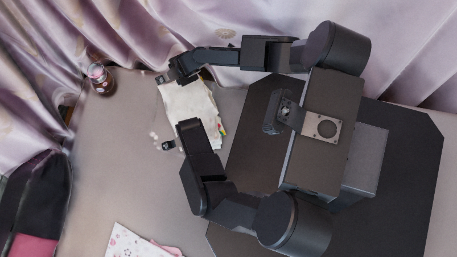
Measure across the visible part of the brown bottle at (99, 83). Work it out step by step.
Real span ≈ 8.1 cm
Edges: (92, 88), (112, 77)
Span in pixels = √((112 - 92)² + (88 - 77)²) = 23 px
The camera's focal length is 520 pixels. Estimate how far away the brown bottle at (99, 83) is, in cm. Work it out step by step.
Distance from the camera = focal length · real span / span in pixels = 520 · 8.1 / 23 = 183.1 cm
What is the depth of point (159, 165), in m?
1.798
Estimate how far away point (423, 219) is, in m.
1.488
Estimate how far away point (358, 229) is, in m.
1.484
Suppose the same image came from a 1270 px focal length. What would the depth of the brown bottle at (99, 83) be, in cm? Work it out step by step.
Distance from the camera = focal length · real span / span in pixels = 1270 · 8.1 / 23 = 447.3 cm
